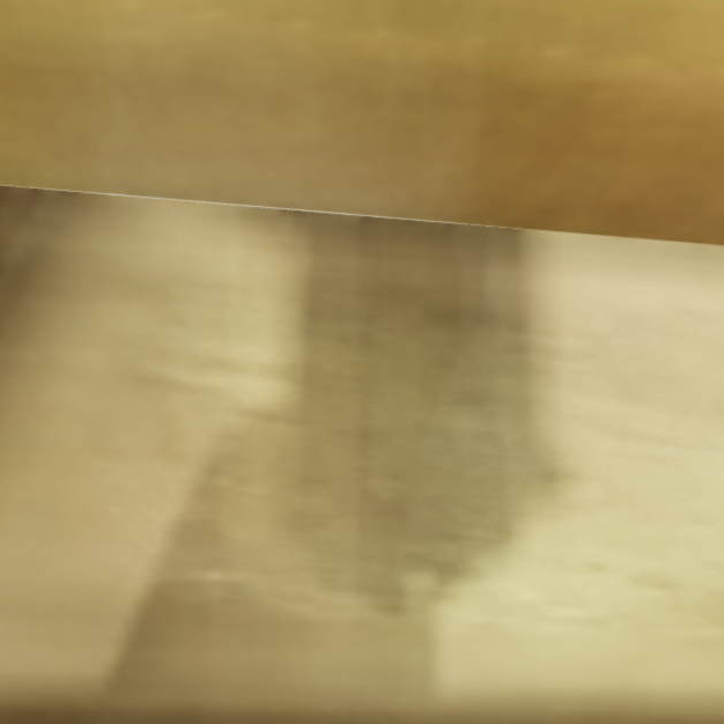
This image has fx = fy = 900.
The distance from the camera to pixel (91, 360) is 0.29 m.
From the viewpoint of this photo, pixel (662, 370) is 0.30 m away.
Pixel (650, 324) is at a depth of 0.31 m.
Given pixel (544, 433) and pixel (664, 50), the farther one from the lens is pixel (544, 433).
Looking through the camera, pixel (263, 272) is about 0.30 m away.
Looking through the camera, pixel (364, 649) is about 0.26 m away.
